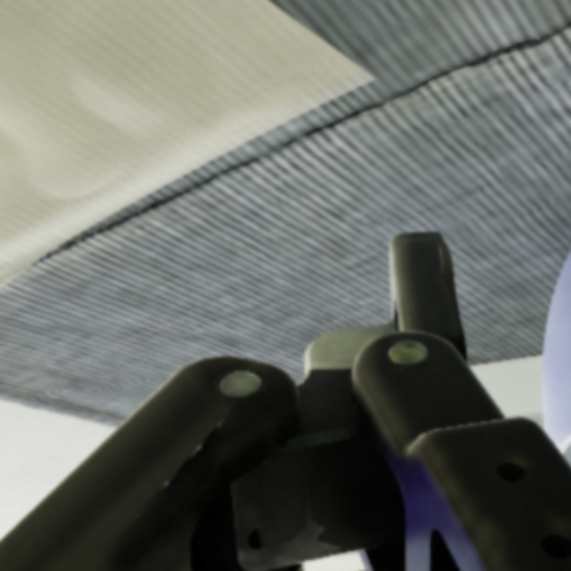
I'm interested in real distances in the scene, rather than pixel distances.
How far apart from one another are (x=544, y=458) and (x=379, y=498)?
0.032m

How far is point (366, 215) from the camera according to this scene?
1.041 ft

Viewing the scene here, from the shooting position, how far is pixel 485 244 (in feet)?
1.137

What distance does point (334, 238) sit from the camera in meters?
0.327

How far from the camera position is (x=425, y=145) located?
0.288 metres

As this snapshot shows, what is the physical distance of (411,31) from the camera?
244mm

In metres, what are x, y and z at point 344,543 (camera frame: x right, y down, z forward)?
(0.007, 0.028, 0.125)

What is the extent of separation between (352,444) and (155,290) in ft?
0.740

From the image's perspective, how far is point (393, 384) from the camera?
117mm

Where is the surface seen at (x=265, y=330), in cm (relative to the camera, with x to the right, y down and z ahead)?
(-0.7, 1.5, 38.1)

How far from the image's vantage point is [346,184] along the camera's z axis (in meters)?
0.300

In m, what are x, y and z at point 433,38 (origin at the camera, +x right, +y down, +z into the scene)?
(0.032, -0.054, 0.247)

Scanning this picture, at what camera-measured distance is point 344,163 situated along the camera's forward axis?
0.951ft

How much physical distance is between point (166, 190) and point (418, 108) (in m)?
0.066

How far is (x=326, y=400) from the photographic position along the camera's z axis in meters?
0.125

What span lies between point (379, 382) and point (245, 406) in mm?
14
